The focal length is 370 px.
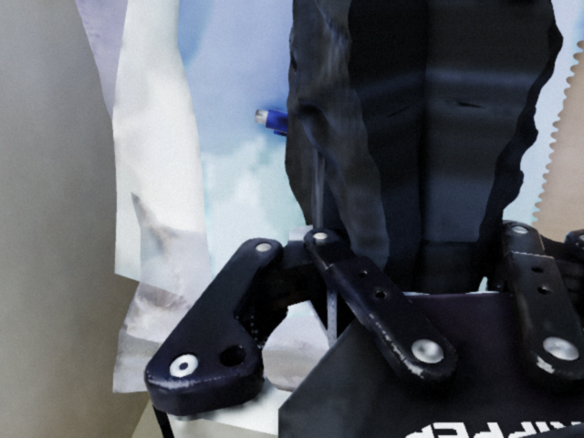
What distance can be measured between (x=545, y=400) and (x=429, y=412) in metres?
0.02

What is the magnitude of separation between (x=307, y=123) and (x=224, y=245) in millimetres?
144

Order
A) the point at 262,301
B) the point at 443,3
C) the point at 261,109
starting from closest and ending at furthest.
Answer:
the point at 443,3
the point at 262,301
the point at 261,109

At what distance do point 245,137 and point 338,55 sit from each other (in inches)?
5.74

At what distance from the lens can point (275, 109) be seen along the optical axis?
217 mm

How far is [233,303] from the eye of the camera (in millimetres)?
95

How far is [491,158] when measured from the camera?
0.10 meters

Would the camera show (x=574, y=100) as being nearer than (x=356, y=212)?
No

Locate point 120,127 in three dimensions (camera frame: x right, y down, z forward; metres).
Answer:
(-0.100, -0.054, 0.224)

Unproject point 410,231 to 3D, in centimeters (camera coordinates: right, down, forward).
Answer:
(3.6, 0.4, 11.2)

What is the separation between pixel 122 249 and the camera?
0.854ft

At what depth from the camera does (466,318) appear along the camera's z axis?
87 millimetres

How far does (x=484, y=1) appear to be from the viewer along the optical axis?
9.2 cm

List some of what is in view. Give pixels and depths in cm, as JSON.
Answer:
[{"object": "pen", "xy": [271, 117], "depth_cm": 21.3}]

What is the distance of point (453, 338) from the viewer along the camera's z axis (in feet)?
0.27

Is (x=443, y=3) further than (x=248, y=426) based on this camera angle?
Yes

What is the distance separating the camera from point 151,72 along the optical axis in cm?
21.1
